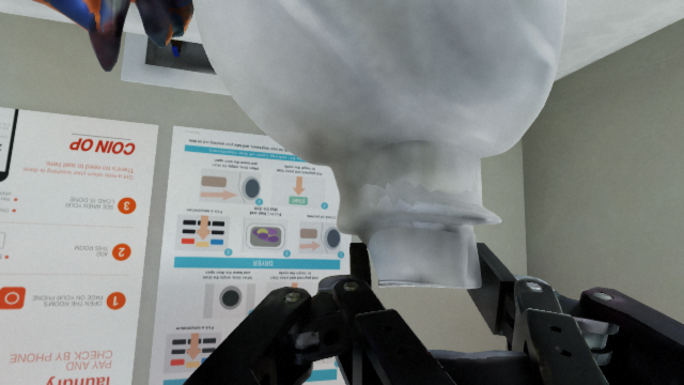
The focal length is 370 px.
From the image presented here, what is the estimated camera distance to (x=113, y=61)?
0.437 meters

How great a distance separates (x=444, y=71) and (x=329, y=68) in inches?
1.67

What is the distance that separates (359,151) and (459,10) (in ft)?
0.196

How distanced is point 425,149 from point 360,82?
1.46 inches

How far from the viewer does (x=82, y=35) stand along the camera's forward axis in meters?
0.777

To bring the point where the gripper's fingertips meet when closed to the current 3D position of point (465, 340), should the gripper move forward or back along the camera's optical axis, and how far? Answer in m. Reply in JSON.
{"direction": "forward", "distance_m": 0.771}

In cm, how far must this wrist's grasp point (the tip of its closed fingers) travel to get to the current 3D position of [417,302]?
79.8

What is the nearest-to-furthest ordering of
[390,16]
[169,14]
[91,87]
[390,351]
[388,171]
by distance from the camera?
[390,351] → [390,16] → [388,171] → [169,14] → [91,87]

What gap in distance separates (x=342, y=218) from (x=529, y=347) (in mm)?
83

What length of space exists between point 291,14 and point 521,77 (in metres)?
0.088

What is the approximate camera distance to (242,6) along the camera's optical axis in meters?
0.116

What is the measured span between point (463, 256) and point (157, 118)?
81.4 cm

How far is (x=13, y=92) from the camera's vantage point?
2.390 feet

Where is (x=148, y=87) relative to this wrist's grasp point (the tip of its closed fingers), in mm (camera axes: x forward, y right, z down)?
(631, -450, -257)

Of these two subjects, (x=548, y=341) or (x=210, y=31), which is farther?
(x=210, y=31)

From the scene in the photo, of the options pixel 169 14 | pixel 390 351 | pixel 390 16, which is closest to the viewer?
pixel 390 351

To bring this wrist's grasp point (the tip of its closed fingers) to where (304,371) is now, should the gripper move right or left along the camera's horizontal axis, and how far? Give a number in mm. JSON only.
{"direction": "left", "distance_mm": 45}

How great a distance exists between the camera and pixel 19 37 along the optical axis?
0.743m

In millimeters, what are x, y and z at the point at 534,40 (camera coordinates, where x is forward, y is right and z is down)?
(136, 70, -56)

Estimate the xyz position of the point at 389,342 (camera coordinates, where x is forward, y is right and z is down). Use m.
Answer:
(0.087, 0.011, 0.035)

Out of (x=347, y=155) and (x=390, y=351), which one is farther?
(x=347, y=155)

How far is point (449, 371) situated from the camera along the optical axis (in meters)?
0.088

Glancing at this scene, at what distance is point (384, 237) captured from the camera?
0.485ft

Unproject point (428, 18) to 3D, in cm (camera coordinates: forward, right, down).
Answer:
(12.7, 2.9, -5.9)

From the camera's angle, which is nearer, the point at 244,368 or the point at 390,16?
the point at 244,368

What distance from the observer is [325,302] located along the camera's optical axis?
0.399 ft

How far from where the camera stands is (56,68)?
75.5 centimetres
